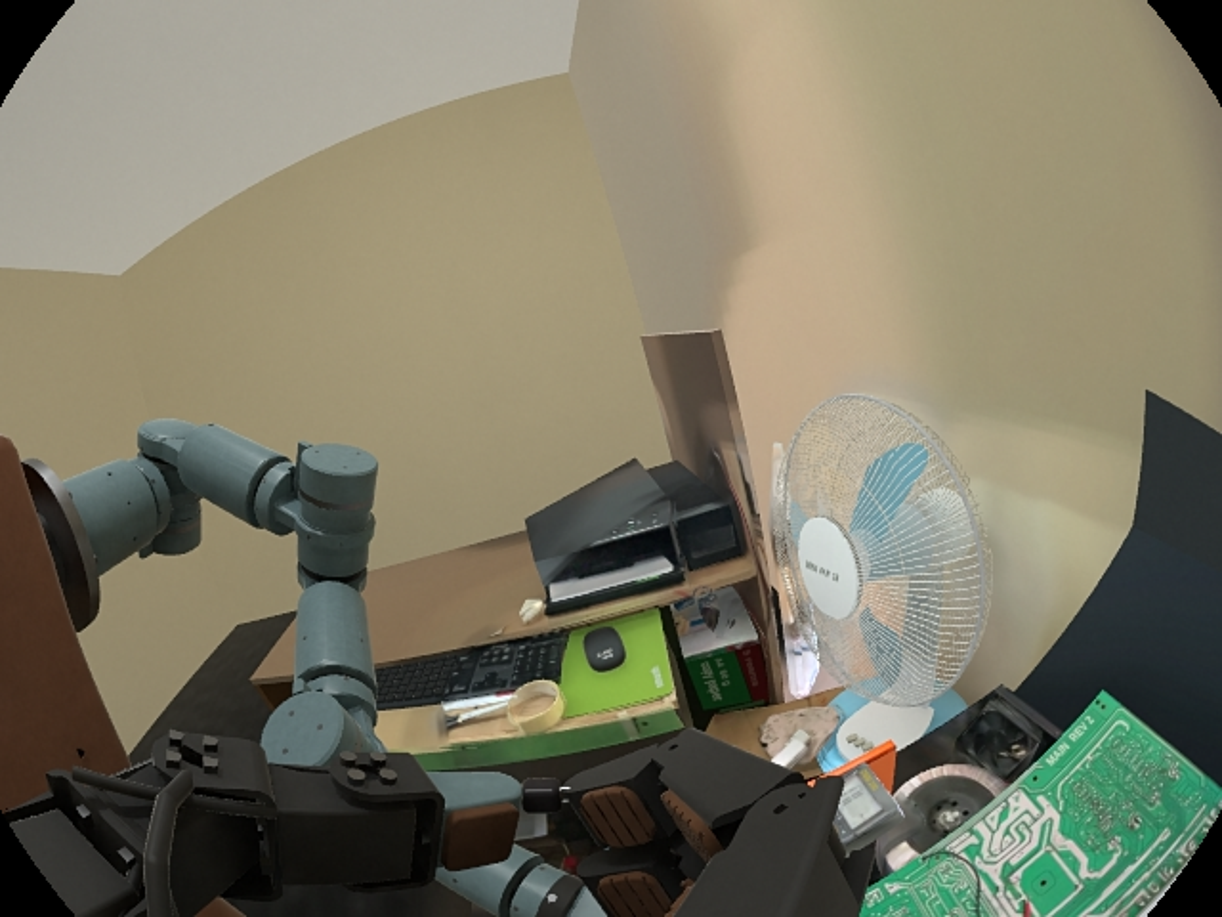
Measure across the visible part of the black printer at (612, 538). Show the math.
Actual size ≈ 34.2 cm
Opposite edges: (535, 561), (729, 505)
Apparent size = √((729 - 535)² + (561 - 505)²) = 202 px
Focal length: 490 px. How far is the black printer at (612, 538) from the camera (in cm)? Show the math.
Depth = focal length · actual size / apparent size = 490 · 34.2 / 202 = 83.0 cm
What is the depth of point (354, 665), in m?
0.293
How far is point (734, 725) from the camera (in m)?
0.770
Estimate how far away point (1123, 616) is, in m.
0.277
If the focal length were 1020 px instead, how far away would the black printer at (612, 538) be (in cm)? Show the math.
Depth = focal length · actual size / apparent size = 1020 · 34.2 / 202 = 172.7 cm
